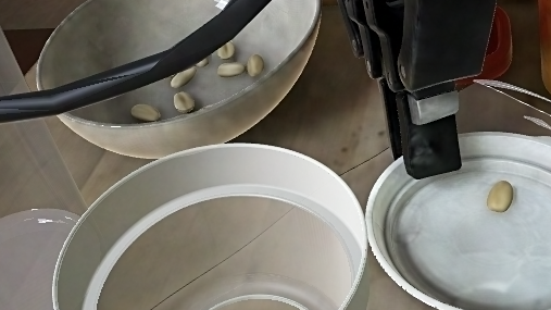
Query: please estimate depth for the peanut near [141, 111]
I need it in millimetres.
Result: 353
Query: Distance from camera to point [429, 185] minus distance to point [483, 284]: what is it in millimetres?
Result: 42
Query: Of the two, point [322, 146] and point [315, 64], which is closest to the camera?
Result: point [322, 146]
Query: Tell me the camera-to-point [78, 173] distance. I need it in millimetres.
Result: 347
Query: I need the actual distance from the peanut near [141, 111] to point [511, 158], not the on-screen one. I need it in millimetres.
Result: 185
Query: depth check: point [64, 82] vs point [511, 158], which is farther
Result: point [64, 82]
